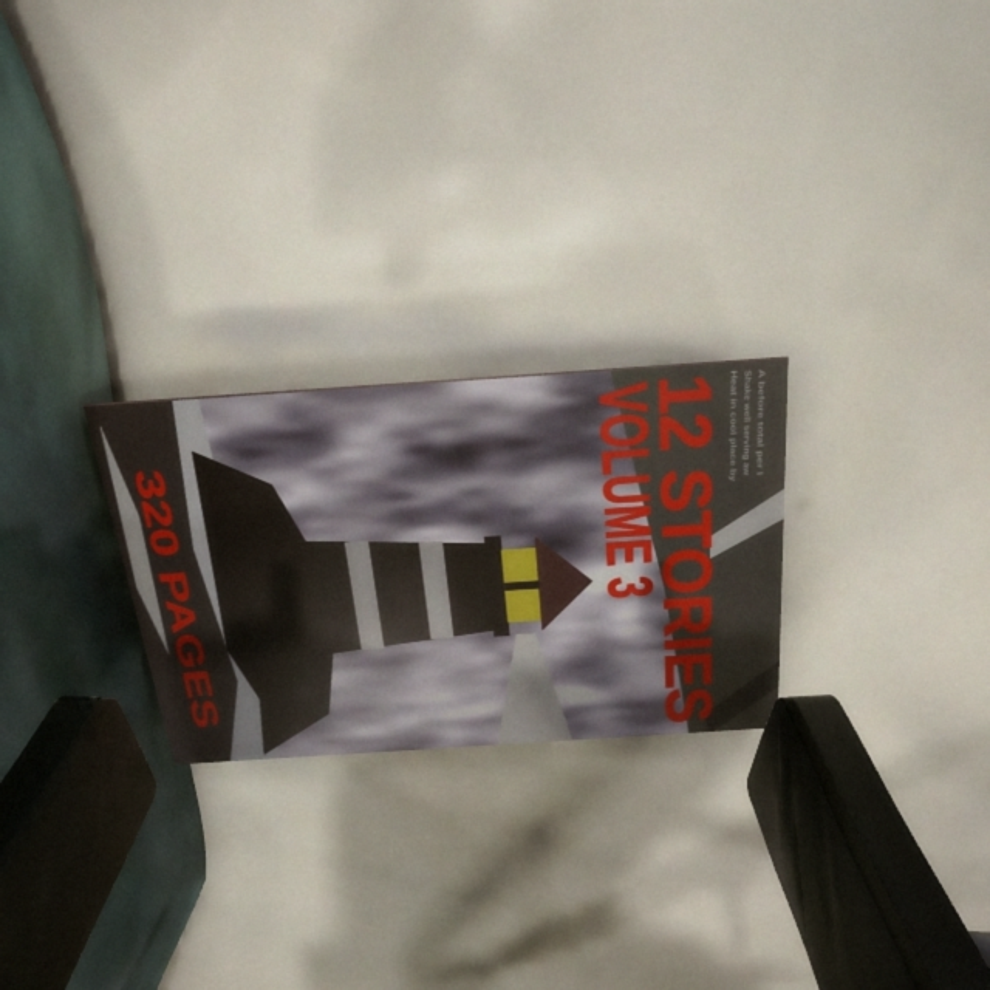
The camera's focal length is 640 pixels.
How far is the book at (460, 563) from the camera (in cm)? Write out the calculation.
Physical size: about 17.0 cm
Opposite edges: (130, 586), (782, 541)
Size in the image = sqrt((782 - 130)^2 + (586 - 541)^2) = 654 px
Distance from the camera = focal length * physical size / size in the image = 640 * 17.0 / 654 = 16.6 cm
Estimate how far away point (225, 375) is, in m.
0.19
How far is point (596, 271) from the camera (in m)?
0.18
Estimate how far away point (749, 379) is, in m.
0.15
